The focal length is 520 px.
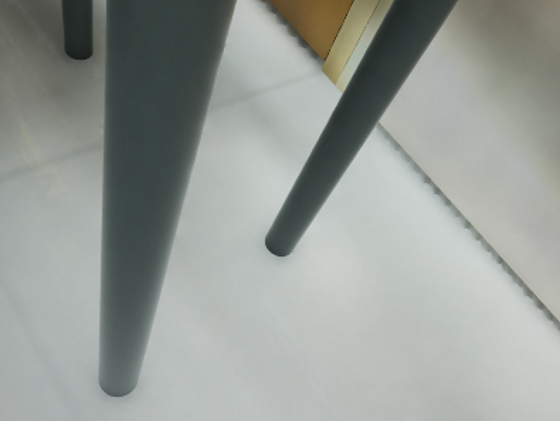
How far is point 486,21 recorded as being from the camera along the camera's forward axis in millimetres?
416

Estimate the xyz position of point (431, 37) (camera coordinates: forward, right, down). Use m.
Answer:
(0.252, 0.071, -0.081)

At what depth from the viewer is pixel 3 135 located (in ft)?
1.325

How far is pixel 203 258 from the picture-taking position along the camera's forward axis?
397 millimetres

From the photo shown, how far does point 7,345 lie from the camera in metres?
0.318

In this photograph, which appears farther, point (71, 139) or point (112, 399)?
point (71, 139)

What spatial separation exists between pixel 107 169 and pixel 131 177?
0.034 ft

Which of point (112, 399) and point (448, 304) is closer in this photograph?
point (112, 399)

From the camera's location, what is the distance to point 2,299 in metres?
0.333

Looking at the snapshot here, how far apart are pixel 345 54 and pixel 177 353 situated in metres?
0.344

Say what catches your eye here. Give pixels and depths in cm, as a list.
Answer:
- grey furniture (168, 107): 11.5 cm

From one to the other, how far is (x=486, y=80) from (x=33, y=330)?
391 millimetres

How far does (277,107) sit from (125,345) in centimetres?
33.0

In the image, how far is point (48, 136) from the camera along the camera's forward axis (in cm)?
41.6

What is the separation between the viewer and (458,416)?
0.389 m

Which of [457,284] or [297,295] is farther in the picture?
[457,284]

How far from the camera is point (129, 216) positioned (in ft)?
0.494

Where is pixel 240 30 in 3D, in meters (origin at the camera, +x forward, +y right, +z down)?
(0.565, -0.044, -0.192)
